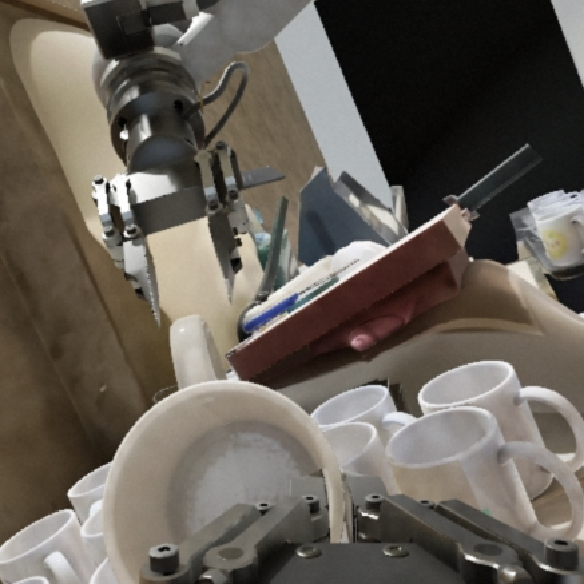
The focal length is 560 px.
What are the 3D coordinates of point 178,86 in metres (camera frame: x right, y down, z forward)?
(-0.086, -0.155, 0.419)

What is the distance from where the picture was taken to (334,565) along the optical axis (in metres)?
0.123

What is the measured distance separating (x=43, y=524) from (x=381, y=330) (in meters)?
0.431

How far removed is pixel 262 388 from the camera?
0.207 metres

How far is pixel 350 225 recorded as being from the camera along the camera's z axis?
4.827 ft

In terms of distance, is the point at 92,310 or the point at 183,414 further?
the point at 92,310

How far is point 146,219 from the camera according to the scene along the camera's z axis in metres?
0.336

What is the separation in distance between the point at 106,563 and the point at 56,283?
0.682 metres

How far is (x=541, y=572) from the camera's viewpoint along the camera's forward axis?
10.9 cm

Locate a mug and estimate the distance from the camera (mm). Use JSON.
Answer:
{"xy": [572, 227], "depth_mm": 1055}

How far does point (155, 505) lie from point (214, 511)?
0.036 metres

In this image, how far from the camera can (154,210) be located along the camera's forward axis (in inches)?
13.12

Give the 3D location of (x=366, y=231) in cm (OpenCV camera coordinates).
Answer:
(19.5, -15.7, 147.2)

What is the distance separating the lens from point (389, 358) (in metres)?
0.634

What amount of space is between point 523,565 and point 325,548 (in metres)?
0.042

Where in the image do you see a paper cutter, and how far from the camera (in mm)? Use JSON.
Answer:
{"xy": [346, 297], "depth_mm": 669}

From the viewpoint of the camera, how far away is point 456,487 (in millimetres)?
381

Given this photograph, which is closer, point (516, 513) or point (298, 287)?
point (516, 513)
